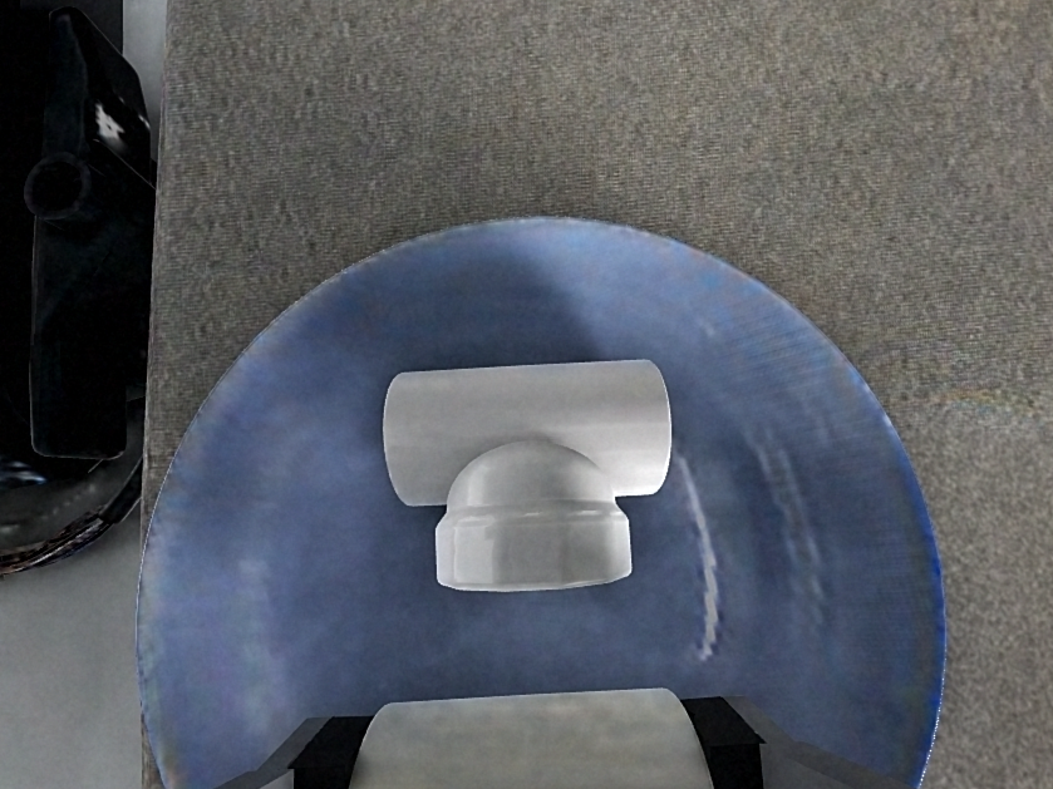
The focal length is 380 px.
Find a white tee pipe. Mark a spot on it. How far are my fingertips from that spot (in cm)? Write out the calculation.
Where the fingertips would meet: pixel (529, 737), depth ~ 8.0 cm
White tee pipe: pixel (511, 518), depth ~ 7.3 cm
Forward = object depth - fingertip depth = 7.3 - 8.0 = -0.7 cm
Right of the fingertips ~ -0.3 cm
Down from the fingertips ~ -4.8 cm
Distance = sqrt(forward**2 + right**2 + down**2) = sqrt((-0.7)**2 + (-0.3)**2 + (-4.8)**2) = 4.9 cm
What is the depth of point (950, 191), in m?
0.13
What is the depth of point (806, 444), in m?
0.10
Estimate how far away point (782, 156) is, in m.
0.13
